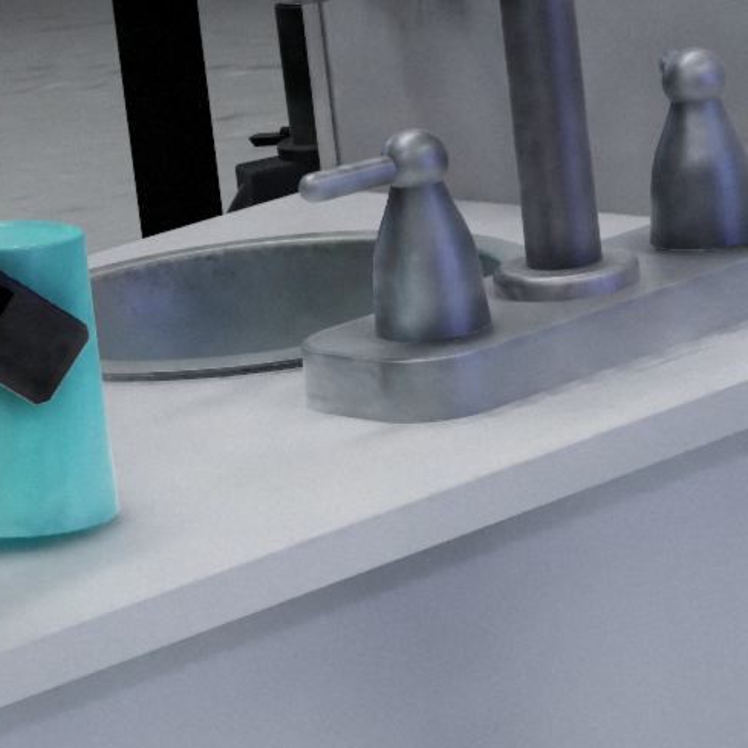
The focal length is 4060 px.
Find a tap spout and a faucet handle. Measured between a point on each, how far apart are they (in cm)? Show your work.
Tap spout: at (569, 242), depth: about 104.5 cm
Faucet handle: at (684, 217), depth: about 107.2 cm
Gap in the image plane: about 3.5 cm
Depth gap = 107.2 - 104.5 = 2.7 cm
Distance = sqrt(gap in the image plane^2 + depth gap^2) = sqrt(3.5^2 + 2.7^2) = 4.4 cm
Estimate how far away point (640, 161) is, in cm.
119.6
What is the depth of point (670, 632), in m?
1.009
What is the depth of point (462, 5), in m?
1.236
